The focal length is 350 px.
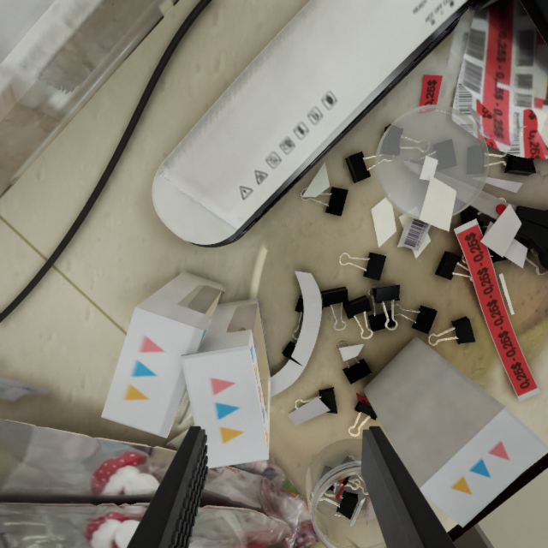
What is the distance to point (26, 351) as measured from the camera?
0.360 metres

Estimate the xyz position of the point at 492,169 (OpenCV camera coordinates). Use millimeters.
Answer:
(211, -101, 335)

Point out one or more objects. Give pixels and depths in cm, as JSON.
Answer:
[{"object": "toy box", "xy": [242, 407], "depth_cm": 22.2}, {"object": "black cord", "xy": [24, 292], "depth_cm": 34.4}, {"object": "long red price strip", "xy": [515, 373], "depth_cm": 36.4}, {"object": "translucent lid", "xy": [460, 160], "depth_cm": 32.1}]

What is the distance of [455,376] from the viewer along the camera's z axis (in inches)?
10.88

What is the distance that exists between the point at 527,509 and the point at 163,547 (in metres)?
1.722

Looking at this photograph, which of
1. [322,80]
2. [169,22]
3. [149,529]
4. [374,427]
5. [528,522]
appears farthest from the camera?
[528,522]

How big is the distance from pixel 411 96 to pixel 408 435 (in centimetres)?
29.8

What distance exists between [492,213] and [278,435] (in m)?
0.310

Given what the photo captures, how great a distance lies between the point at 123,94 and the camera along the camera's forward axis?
323mm

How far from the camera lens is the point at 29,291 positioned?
346 millimetres

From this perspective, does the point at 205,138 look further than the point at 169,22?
No

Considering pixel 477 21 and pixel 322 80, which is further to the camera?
pixel 477 21

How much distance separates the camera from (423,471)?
238 millimetres

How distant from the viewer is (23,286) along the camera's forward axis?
0.350m

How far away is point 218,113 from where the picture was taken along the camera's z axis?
0.264 metres

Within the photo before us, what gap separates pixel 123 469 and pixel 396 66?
0.434 meters

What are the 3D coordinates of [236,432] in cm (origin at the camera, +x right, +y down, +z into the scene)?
(-2.4, 10.3, 22.5)

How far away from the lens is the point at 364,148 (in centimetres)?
33.1
